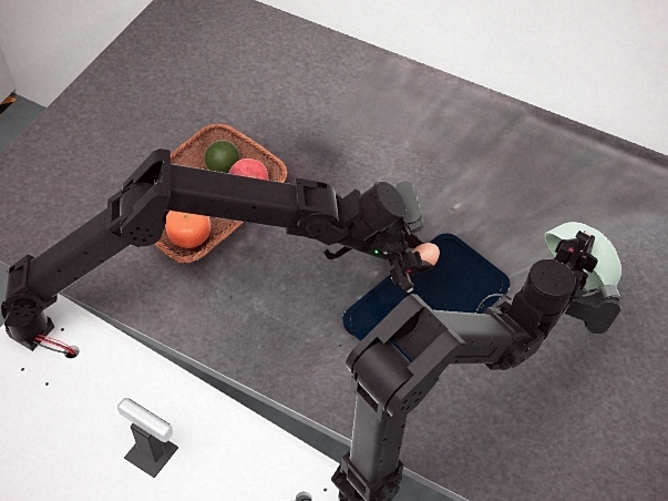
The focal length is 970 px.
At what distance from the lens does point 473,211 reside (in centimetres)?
175.6

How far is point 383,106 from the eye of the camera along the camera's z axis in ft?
6.257

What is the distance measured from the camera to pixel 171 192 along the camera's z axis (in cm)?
132.2

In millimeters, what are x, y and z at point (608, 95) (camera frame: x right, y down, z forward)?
(509, -287, 1802)

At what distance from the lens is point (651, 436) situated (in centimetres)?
150.0

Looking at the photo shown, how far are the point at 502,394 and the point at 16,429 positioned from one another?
76.2 centimetres

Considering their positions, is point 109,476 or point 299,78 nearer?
point 109,476

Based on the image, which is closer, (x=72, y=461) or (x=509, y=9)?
(x=72, y=461)

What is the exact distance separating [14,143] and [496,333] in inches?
42.34

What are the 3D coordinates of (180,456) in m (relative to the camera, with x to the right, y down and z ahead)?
(-0.234, 0.313, 1.478)

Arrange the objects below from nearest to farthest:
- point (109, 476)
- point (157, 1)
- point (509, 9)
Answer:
point (109, 476) → point (509, 9) → point (157, 1)

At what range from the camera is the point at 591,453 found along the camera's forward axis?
148.4 cm

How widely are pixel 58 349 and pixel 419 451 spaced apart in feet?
1.991

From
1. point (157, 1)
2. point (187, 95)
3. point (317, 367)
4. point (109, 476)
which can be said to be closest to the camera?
point (109, 476)

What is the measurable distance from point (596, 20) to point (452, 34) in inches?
11.86

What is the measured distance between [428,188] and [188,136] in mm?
470

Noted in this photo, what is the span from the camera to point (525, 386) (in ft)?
5.090

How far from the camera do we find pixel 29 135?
1.872m

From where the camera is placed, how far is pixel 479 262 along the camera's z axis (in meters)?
1.683

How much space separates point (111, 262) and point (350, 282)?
1.377ft

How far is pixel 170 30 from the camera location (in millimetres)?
2039

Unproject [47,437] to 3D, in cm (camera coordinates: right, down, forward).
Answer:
(-44.1, 28.7, 149.4)

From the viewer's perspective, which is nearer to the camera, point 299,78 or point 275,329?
point 275,329
